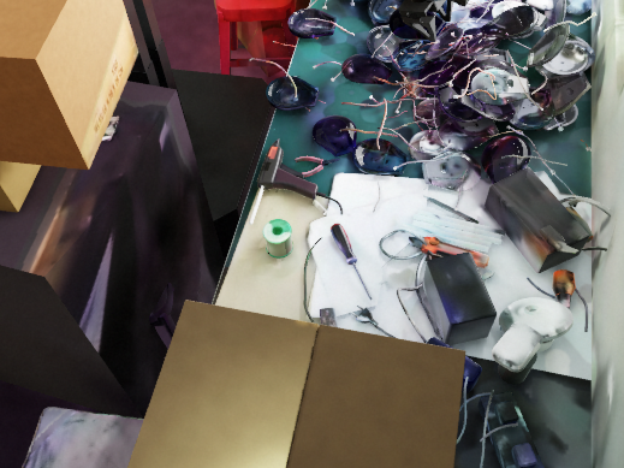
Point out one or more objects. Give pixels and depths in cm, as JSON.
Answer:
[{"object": "black box", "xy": [476, 312], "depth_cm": 122.7}, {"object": "white paper sheet", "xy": [388, 213], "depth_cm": 145.1}, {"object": "hollow teardrop-shaped shell", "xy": [287, 89], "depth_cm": 165.0}]

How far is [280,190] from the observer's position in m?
1.502

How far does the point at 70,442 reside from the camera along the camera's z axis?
161.8 centimetres

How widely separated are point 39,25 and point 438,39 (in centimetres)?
94.1

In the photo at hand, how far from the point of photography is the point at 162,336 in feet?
5.929

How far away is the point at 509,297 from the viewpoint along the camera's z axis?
52.74 inches

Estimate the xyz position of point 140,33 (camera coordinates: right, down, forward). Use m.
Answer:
(-0.461, -0.539, 1.865)

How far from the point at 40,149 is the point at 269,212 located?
482 mm

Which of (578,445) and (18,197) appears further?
(18,197)

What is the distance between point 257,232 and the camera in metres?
1.445

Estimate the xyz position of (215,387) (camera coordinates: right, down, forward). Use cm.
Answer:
(-11.5, 18.3, 84.0)

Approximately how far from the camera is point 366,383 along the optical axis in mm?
837

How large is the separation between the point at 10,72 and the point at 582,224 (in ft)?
3.443

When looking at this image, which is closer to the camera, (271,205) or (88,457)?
(271,205)

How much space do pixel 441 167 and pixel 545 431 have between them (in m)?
0.550

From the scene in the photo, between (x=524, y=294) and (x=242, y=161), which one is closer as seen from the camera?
(x=524, y=294)

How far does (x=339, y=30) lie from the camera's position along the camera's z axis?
1.772 metres

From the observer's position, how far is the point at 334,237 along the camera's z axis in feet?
4.587
